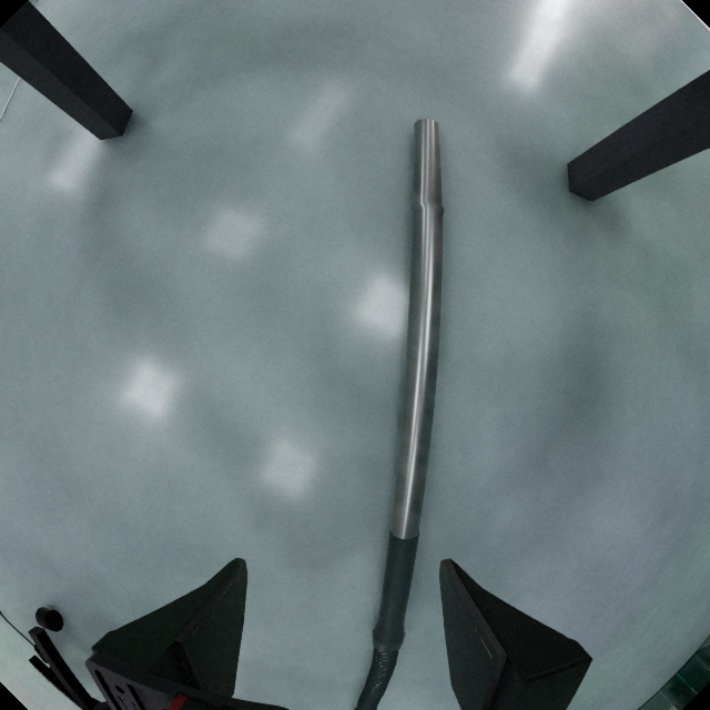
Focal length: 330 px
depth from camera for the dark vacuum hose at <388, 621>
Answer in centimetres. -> 31.6 centimetres.
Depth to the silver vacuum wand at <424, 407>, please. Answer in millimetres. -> 300 millimetres.
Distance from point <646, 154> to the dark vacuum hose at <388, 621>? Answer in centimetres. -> 59.0 centimetres.
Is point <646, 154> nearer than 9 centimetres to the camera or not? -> Nope.
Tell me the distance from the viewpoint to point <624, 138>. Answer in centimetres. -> 21.0 centimetres.
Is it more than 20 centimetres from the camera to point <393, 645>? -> Yep.
